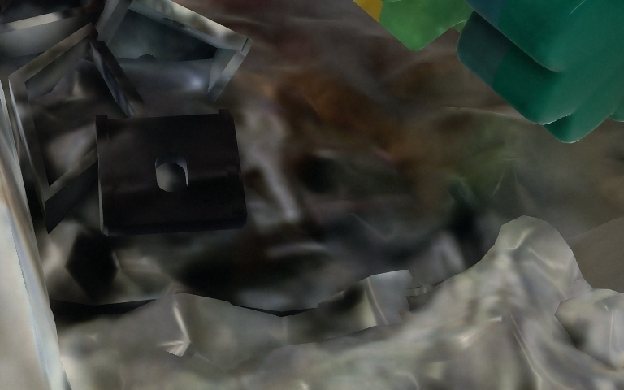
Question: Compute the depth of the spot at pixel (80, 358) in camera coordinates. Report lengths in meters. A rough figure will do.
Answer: 0.35m.

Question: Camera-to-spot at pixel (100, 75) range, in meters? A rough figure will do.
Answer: 0.40m.

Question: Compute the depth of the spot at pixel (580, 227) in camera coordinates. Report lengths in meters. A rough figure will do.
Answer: 0.40m.

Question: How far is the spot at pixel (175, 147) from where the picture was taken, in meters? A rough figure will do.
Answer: 0.37m.

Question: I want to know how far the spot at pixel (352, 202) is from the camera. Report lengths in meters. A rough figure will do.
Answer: 0.39m.

